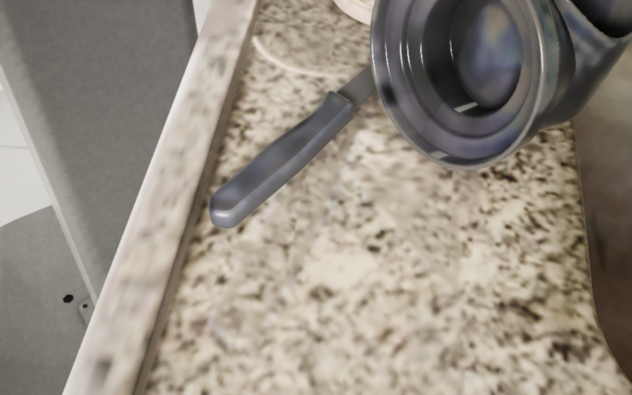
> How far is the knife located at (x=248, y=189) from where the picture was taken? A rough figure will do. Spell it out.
thirteen inches
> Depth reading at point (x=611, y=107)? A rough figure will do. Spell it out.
twenty-four inches
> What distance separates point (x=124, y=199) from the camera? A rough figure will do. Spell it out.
twenty-five inches
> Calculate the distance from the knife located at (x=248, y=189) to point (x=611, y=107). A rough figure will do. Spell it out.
fifteen inches
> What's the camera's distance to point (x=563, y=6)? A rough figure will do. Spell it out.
twelve inches
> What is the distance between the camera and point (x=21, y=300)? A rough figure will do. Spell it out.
thirty-seven inches
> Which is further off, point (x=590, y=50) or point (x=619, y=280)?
point (x=619, y=280)
